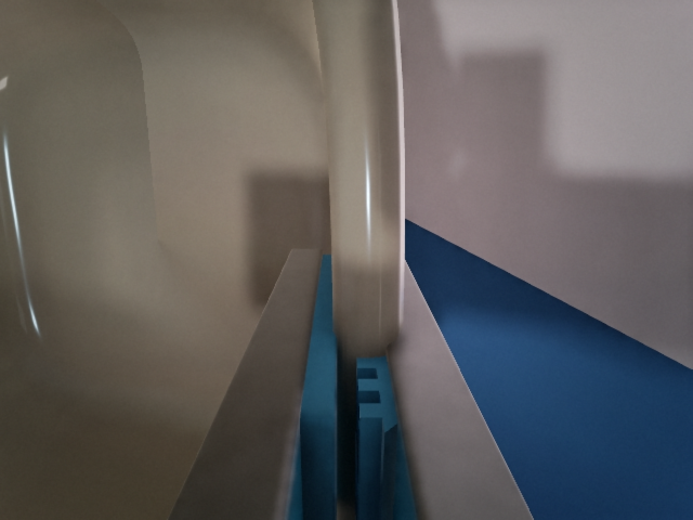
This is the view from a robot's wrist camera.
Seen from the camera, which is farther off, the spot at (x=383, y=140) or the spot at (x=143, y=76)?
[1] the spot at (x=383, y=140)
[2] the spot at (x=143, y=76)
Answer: 2
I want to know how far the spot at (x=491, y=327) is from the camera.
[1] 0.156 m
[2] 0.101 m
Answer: 1
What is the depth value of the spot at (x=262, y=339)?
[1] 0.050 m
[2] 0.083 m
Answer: 1
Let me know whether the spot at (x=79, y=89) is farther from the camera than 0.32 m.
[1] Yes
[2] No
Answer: 2
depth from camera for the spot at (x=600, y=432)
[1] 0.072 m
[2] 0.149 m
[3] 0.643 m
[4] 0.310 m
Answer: 2
